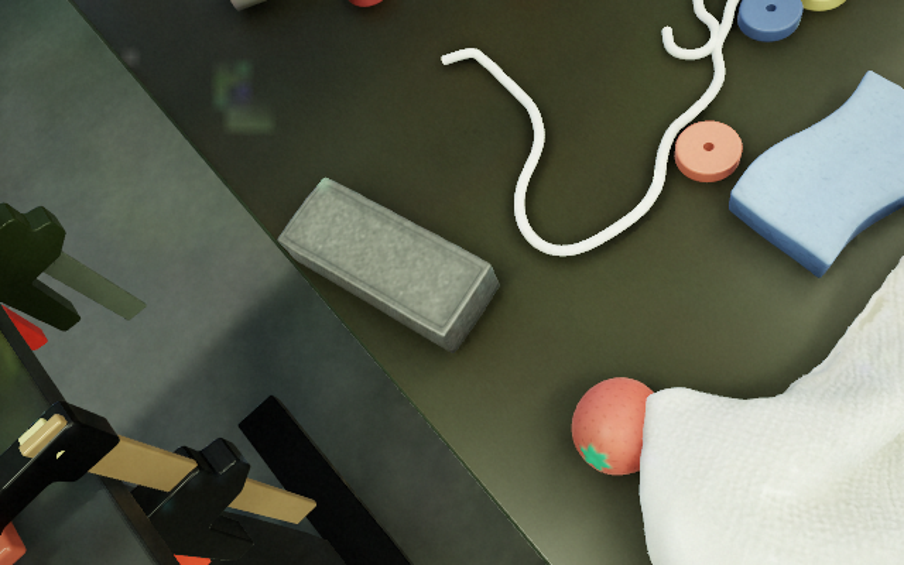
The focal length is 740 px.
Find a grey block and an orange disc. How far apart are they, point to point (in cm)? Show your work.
Grey block: pixel (353, 250), depth ≈ 43.0 cm
Orange disc: pixel (698, 157), depth ≈ 42.7 cm
Offset in the image plane ≈ 20.7 cm
Depth offset = 43.0 - 42.7 = 0.3 cm
Total distance = sqrt(offset in the image plane^2 + depth offset^2) = sqrt(20.7^2 + 0.3^2) = 20.7 cm
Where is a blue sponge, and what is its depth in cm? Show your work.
Pixel: (834, 174)
Edge pixels: (800, 131), (878, 221)
Size in the image = sqrt((878 - 800)^2 + (221 - 131)^2) = 119 px
True size ≈ 6.3 cm
Depth = focal length * true size / size in the image = 740 * 6.3 / 119 = 39.2 cm
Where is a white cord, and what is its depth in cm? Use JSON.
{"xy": [694, 112], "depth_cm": 44.0}
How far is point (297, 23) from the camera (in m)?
0.556
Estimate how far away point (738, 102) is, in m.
0.449
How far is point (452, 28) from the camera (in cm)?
52.1
